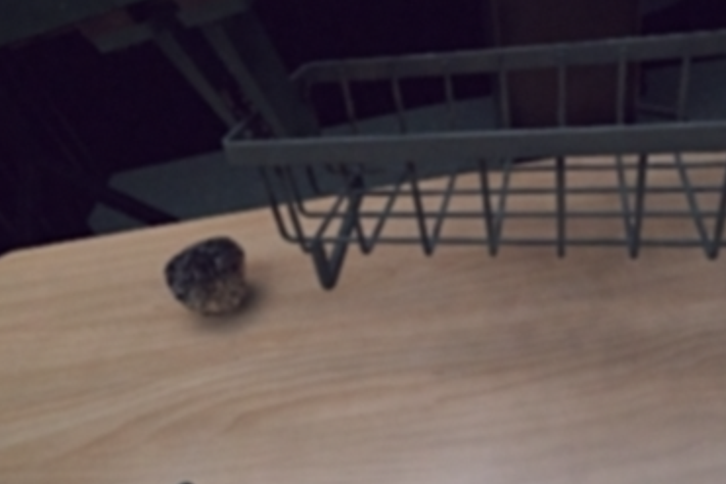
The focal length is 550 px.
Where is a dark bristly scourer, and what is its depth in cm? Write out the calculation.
Location: (224, 277)
Edge pixels: (197, 241), (219, 313)
Size in pixels = √((219 − 197)² + (313 − 241)²) = 75 px
True size ≈ 5.8 cm
Depth = focal length × true size ÷ size in pixels = 550 × 5.8 ÷ 75 = 42.5 cm
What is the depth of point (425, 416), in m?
0.33
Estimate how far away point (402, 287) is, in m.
0.43
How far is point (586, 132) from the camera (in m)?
0.18
